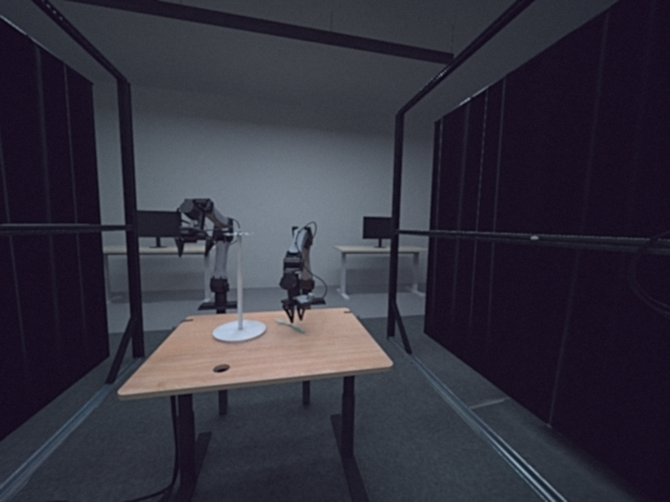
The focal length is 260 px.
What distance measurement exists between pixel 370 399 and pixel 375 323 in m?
1.288

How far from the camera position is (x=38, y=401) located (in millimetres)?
1446

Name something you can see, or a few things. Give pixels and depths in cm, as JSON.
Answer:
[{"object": "white hook stand", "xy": [231, 333], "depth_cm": 104.8}]

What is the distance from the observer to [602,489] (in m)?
1.074

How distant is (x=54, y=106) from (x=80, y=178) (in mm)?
431

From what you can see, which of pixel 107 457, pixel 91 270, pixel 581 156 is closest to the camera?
pixel 107 457

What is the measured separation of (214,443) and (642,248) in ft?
5.903

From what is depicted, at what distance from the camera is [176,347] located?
3.113 ft

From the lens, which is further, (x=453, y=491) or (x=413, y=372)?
(x=413, y=372)

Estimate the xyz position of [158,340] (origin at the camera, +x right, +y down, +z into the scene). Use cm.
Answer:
(-158.3, 80.5, 234.0)

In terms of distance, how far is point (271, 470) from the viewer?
1125 mm

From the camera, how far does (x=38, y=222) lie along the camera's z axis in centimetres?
145.2

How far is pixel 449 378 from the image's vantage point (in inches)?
72.74

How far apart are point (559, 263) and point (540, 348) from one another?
1.589ft

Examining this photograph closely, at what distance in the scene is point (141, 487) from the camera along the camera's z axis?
1045 mm

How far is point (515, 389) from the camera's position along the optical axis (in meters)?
1.613

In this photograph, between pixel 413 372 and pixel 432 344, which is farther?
pixel 432 344

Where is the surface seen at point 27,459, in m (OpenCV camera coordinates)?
(-1.363, 0.923, 1.158)
